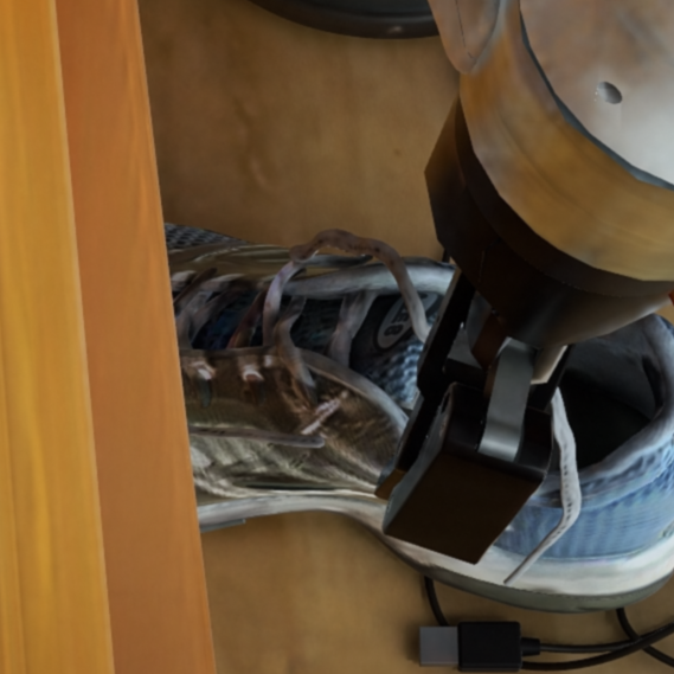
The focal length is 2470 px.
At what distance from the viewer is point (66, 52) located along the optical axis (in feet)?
1.43

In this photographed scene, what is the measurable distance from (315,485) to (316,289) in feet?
0.20

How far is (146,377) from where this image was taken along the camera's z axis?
417 mm

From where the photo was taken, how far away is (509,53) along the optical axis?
0.51m

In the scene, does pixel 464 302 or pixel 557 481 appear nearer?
pixel 464 302

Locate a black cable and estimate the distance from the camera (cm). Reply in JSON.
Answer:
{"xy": [498, 639], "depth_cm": 77.3}

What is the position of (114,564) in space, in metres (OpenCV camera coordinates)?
(-0.036, 0.037, 0.400)

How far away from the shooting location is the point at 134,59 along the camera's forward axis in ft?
1.45

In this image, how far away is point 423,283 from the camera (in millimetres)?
715

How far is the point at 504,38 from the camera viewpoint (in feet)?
1.69

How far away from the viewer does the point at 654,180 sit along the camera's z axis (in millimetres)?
501

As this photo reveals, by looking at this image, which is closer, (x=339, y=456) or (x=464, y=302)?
(x=464, y=302)

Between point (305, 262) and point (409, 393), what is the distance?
5.3 centimetres

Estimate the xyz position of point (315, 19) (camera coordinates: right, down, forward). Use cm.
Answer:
(-0.7, -11.1, 85.9)

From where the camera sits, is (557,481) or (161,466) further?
(557,481)

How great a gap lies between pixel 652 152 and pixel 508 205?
0.07 metres

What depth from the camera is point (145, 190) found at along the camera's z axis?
0.43 meters
